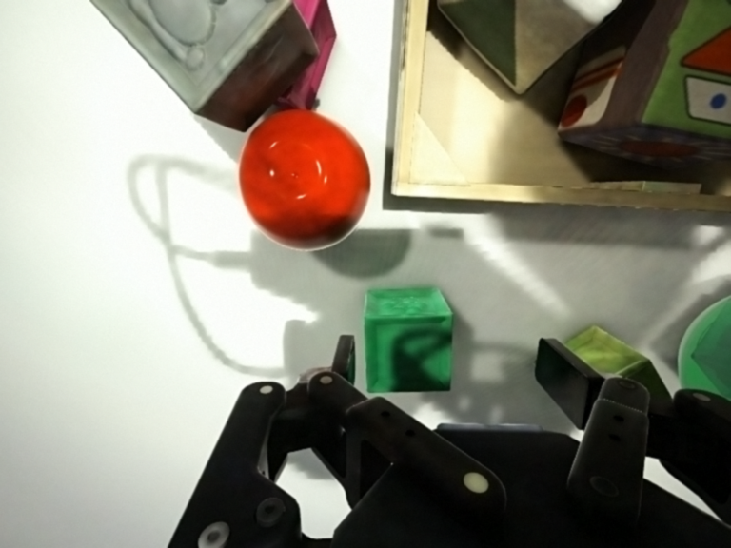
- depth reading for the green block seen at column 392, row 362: 21 centimeters
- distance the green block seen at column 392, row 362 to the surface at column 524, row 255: 13 centimeters
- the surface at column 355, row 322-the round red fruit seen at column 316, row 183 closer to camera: the round red fruit seen at column 316, row 183
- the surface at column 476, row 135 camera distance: 22 centimeters
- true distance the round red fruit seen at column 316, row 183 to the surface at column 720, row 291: 31 centimeters
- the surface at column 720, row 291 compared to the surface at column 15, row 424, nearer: the surface at column 720, row 291
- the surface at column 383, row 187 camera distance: 24 centimeters
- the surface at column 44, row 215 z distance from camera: 25 centimeters
